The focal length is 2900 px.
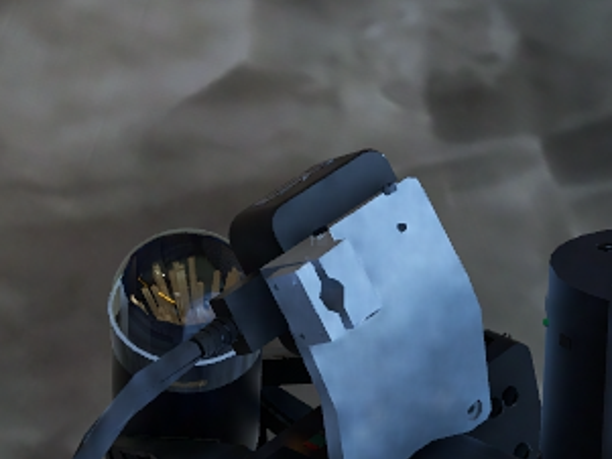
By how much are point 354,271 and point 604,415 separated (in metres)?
0.07

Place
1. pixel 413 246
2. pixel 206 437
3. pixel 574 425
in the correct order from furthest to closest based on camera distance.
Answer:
pixel 206 437
pixel 413 246
pixel 574 425

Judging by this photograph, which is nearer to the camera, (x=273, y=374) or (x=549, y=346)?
(x=549, y=346)

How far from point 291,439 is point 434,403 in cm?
4.0

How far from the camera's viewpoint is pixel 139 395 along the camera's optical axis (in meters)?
0.71

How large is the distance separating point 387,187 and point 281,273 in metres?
0.05

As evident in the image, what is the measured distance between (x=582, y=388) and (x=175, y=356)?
0.11m

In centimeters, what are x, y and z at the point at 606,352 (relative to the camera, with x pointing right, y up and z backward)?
(6.9, -2.8, -66.4)

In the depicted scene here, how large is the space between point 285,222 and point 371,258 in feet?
0.08

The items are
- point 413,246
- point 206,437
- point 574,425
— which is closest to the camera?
point 574,425

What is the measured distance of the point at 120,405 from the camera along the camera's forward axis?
2.323ft

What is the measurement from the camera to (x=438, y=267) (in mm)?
746

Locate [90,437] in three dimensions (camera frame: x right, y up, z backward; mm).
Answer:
(-52, -51, -702)

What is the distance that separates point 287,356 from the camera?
0.82 meters

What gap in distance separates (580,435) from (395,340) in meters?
0.07

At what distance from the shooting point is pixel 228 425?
81.3 centimetres

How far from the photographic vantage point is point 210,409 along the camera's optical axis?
804mm

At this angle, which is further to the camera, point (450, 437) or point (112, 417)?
point (450, 437)

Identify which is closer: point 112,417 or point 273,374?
point 112,417

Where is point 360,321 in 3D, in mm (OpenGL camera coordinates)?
(13, -22, -704)

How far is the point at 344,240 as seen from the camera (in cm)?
70.5

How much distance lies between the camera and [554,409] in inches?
26.92

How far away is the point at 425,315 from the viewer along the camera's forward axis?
29.22 inches
